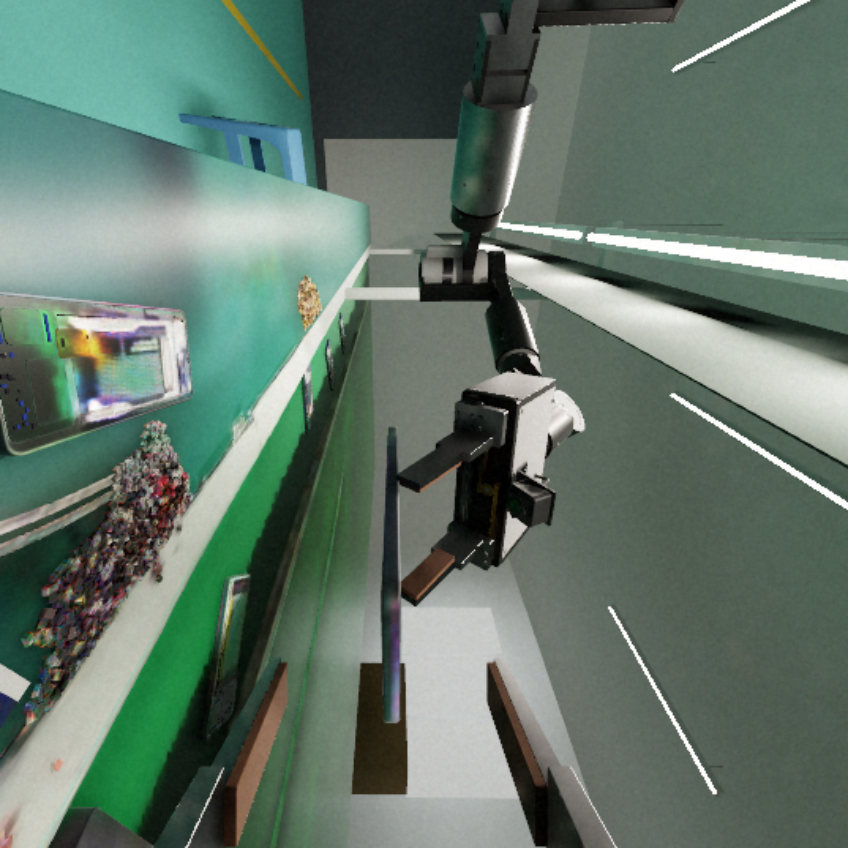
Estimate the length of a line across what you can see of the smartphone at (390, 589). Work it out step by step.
Real size ≈ 16.7 cm
Edge pixels: (390, 426), (390, 723)
Size in pixels = 723 − 426 = 297 px
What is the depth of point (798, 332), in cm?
66.0
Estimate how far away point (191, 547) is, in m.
0.346
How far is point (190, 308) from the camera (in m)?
0.346
